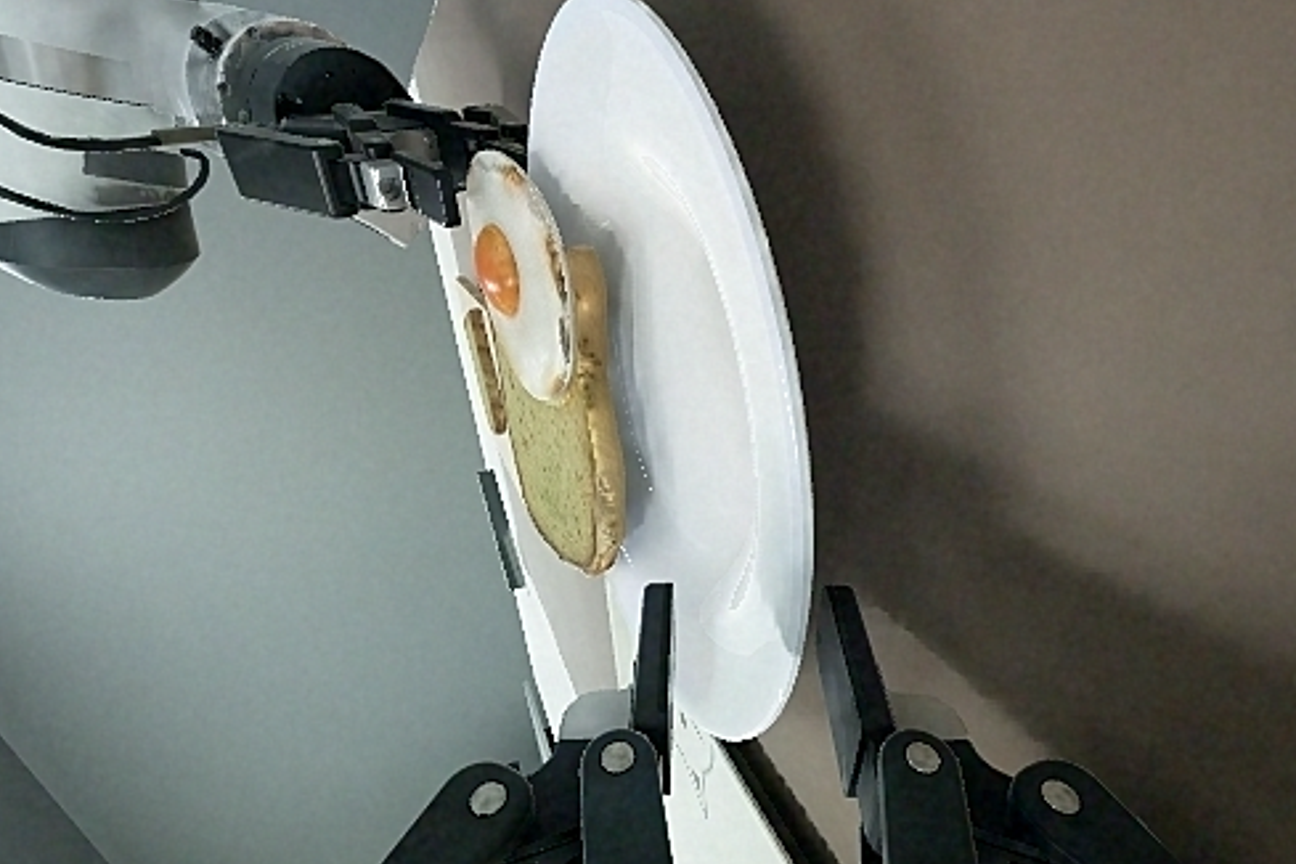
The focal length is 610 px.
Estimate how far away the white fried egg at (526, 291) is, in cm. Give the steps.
Actual size ≈ 9.5 cm
Edge pixels: (492, 151), (553, 397)
Size in the image = sqrt((553 - 492)^2 + (397 - 151)^2) = 253 px
Distance = focal length * actual size / size in the image = 610 * 9.5 / 253 = 22.9 cm
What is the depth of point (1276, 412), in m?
0.069
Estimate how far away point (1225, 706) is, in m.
0.082
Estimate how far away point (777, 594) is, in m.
0.134
